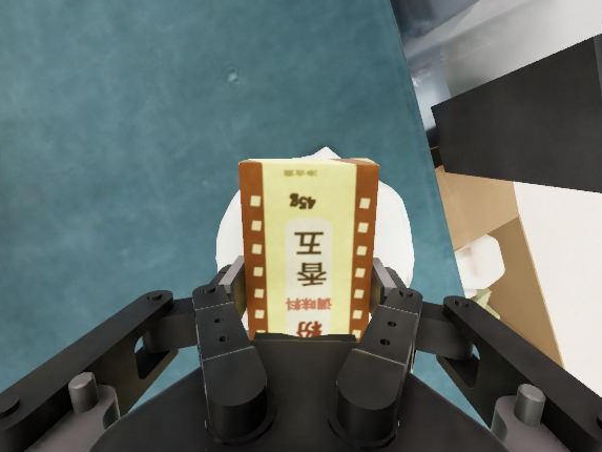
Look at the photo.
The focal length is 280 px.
[request] Is the surface at (186, 272) nearer to the camera than the surface at (498, 70), or the other way round?
A. the surface at (498, 70) B. the surface at (186, 272)
[reply] B
[request] Of the surface at (118, 396) and the surface at (438, 124), is the latter farther from the camera?
A. Yes B. No
[reply] A
[request] How far apart, point to point, are the surface at (186, 272) and the surface at (216, 383)?
A. 26.2 cm B. 36.8 cm C. 51.7 cm D. 72.7 cm
[reply] A
[request] Next: the surface at (216, 383) or the surface at (239, 33), which is closer to the camera?
A. the surface at (216, 383) B. the surface at (239, 33)
[reply] A
[request] Range to the surface at (236, 335)?
A. 7.7 cm B. 23.2 cm C. 16.1 cm D. 11.1 cm
[reply] A
